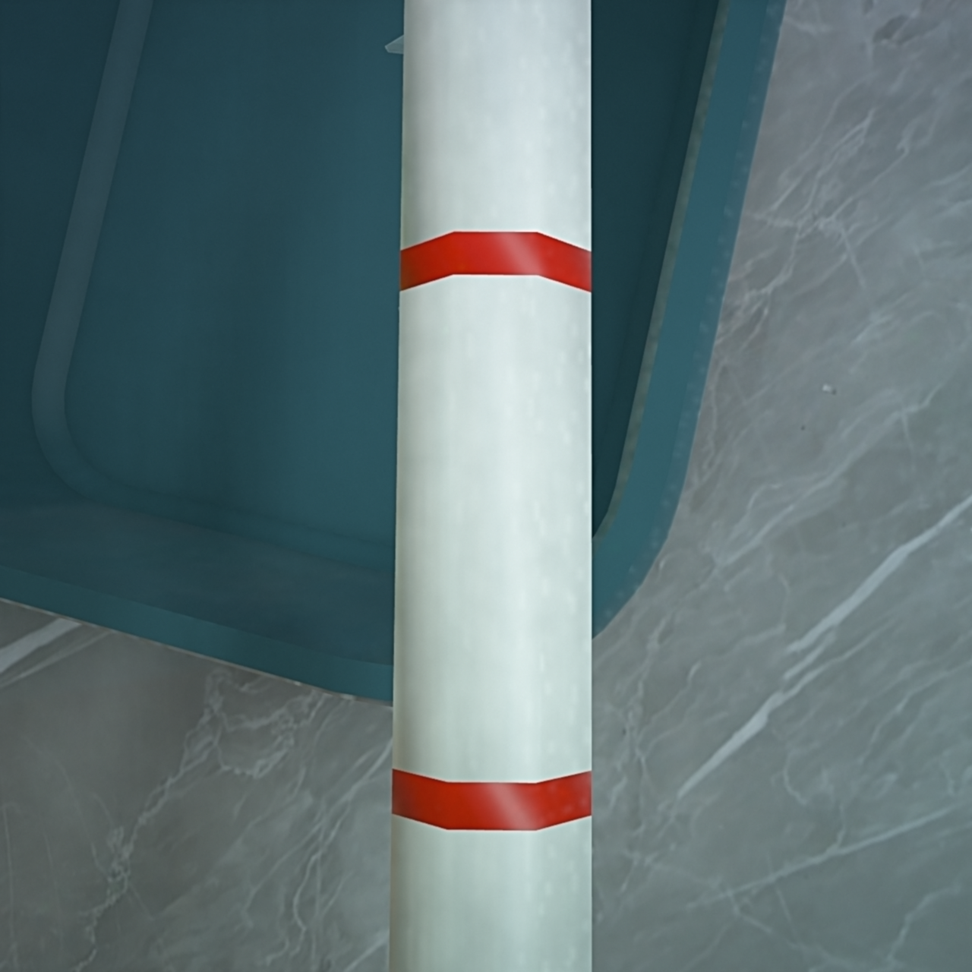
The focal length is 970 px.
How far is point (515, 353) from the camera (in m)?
0.085
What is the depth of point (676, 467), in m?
0.158
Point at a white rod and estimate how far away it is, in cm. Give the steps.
Pixel: (469, 274)
Opposite edges: (396, 486), (591, 486)
Span in the image = 591 − 396 = 195 px
True span ≈ 1.8 cm
Distance = focal length × true span / span in the image = 970 × 1.8 / 195 = 9.0 cm
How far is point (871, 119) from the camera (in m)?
0.220
